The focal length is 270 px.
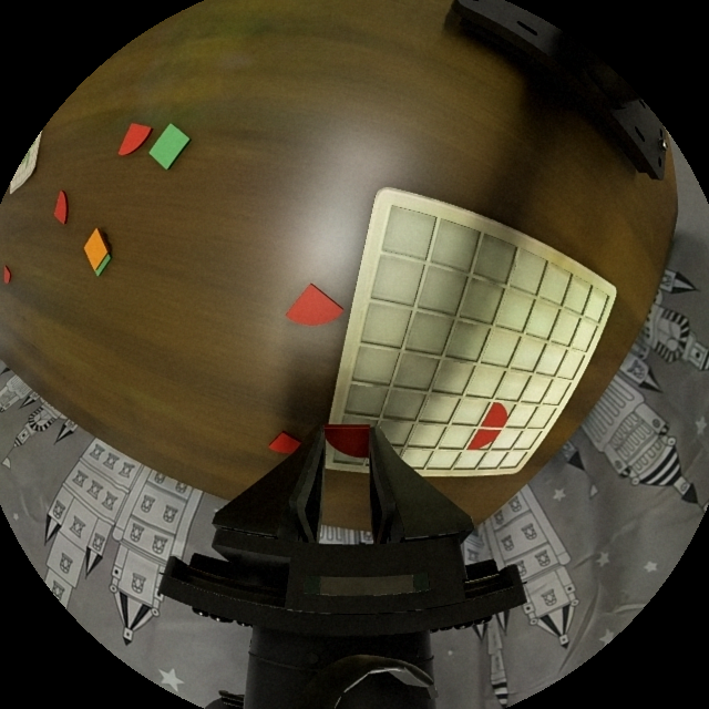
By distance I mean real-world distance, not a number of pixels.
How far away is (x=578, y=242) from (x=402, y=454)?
8.89 inches

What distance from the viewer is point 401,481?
83 mm

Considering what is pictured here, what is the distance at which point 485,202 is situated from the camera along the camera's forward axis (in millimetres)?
129

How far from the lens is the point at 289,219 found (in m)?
0.14

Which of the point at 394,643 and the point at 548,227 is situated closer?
the point at 394,643

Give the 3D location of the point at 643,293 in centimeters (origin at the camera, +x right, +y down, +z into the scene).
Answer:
(29.4, -6.3, 14.9)

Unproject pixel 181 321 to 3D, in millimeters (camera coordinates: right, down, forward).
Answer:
(-124, -23, 161)

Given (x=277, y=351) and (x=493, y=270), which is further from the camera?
(x=277, y=351)

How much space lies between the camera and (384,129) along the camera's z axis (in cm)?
11.1

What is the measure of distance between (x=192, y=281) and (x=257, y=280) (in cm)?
4.8

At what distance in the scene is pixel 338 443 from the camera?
137 mm

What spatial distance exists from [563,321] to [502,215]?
98 millimetres

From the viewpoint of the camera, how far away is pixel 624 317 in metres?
0.16

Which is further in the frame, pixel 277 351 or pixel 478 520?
pixel 478 520

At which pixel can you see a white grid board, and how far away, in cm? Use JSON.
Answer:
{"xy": [510, 342], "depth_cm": 16.9}

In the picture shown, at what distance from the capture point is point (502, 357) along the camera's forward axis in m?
0.17

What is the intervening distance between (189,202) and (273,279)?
78 mm

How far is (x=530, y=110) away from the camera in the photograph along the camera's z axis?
0.09 m
